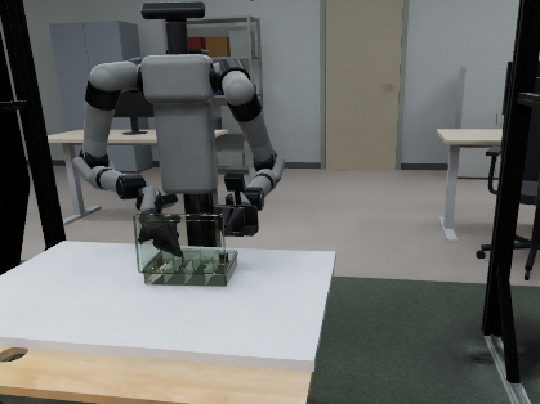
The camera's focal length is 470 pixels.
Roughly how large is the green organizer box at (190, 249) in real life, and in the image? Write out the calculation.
True size: about 24.6 cm
Edges: (135, 249), (237, 249)
Size in pixels = 237 - 135 = 102 px
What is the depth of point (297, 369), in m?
0.786
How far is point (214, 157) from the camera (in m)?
1.467
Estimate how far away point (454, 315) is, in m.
2.289
